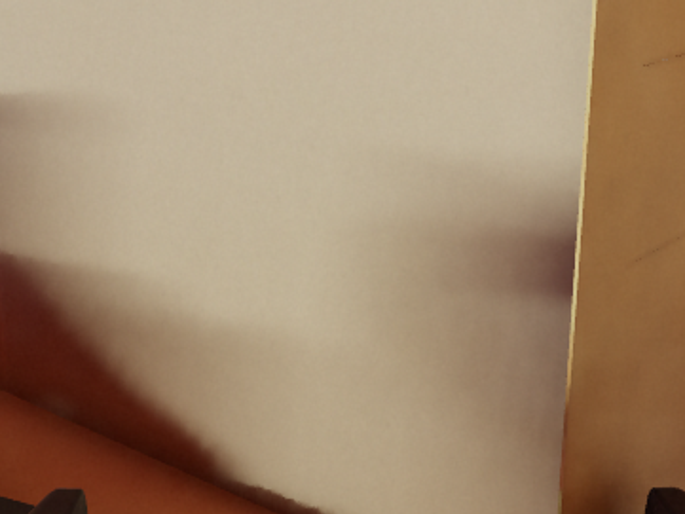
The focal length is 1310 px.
Of the two, the spot at (456, 109) and the spot at (181, 228), which is closest to the camera?
=> spot at (456, 109)
Judging by depth only, is the spot at (97, 304) nearer to the viewer than the spot at (592, 255)? (yes/no)
=> No
If I'm looking through this camera, how far away is the spot at (61, 444) (centimetres)? Just the number.
=> 25.2
Report the depth value at the spot at (21, 351). In centimetres, please. Just the number.
=> 27.1
Depth of the spot at (422, 439) from the viewer (centimetres)? Just the number.
=> 19.8
